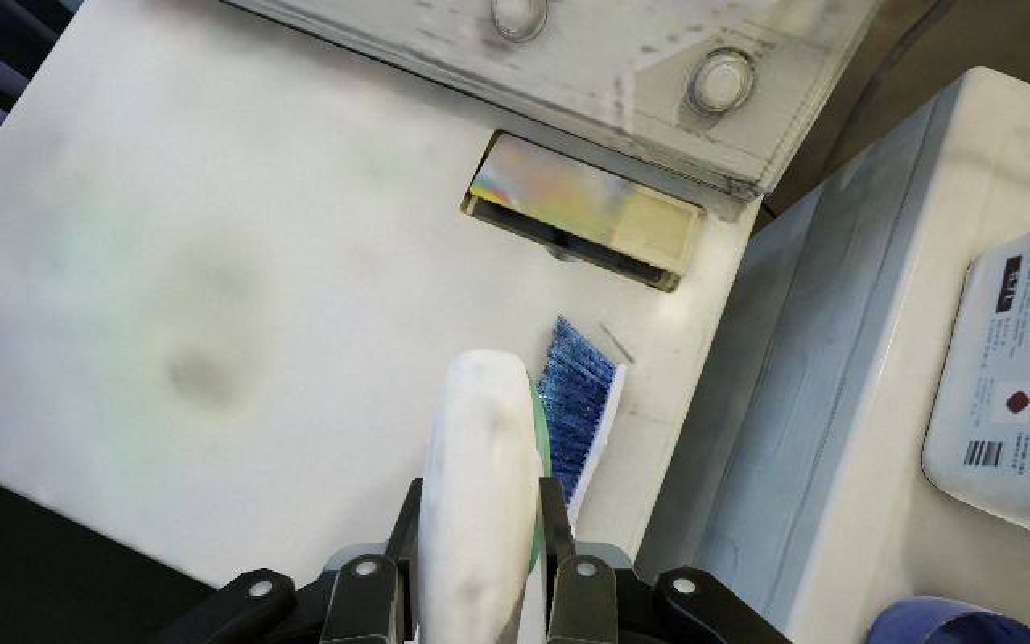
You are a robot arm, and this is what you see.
Operator: 6 cm of clearance, enough for the round knob near 729,87? True or false?
Robot: true
Operator: Length of the shiny rectangular plate (longest side) in centimetres? Digits only.
Robot: 21.6
Operator: How far do you reckon the shiny rectangular plate near 607,205 is from the round knob near 729,87 in centimetres? Digits only.
Robot: 14.0
